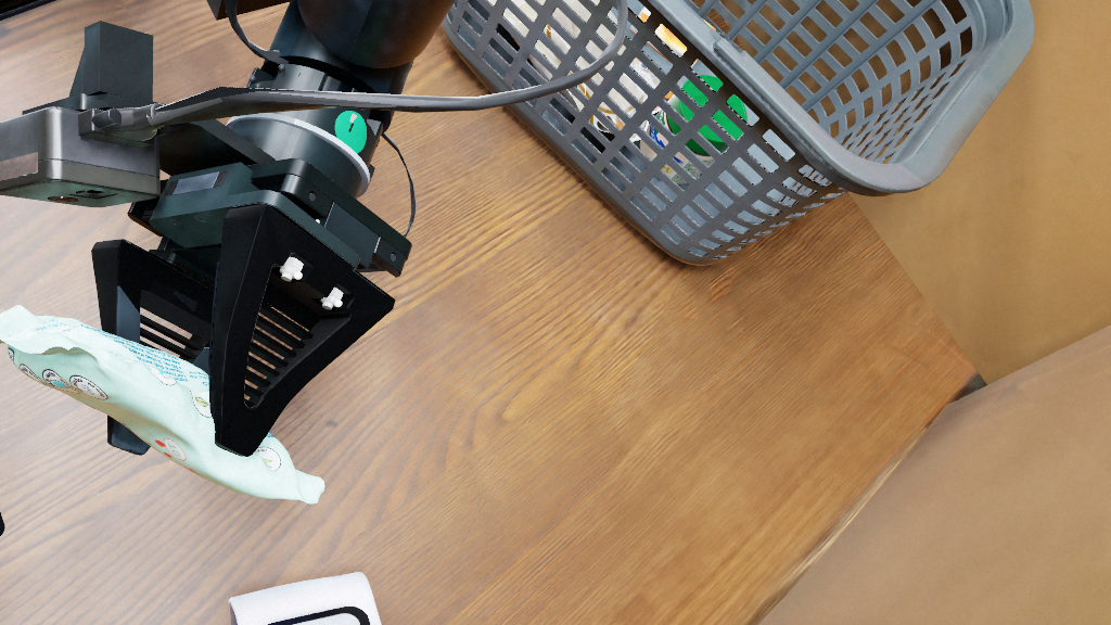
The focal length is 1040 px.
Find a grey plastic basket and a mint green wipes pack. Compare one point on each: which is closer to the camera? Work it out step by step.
Grey plastic basket: pixel (664, 215), depth ≈ 89.0 cm
Mint green wipes pack: pixel (45, 352), depth ≈ 30.6 cm
Comparison: 30.6 < 89.0
Closer to the camera: mint green wipes pack
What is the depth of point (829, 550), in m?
0.904
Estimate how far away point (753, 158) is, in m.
0.768
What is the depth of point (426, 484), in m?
0.800
